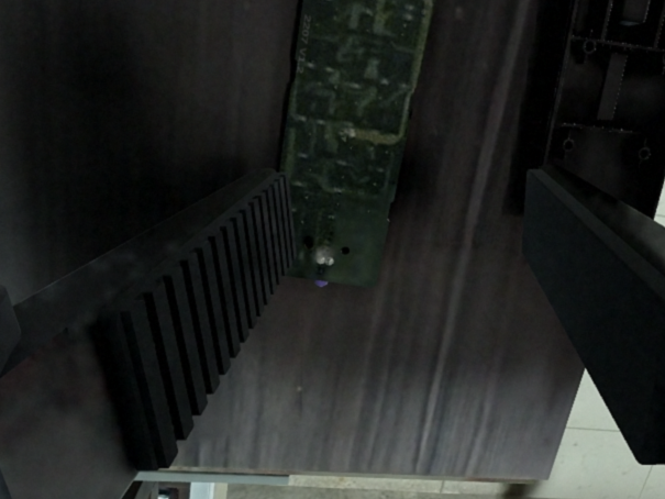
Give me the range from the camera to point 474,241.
Around 16.5 cm
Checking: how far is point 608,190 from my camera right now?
Around 15.2 cm
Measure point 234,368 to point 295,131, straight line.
Around 9.1 cm
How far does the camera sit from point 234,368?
Around 18.5 cm
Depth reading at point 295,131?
Around 14.6 cm
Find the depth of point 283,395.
Around 18.9 cm
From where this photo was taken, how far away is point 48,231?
Around 16.8 cm
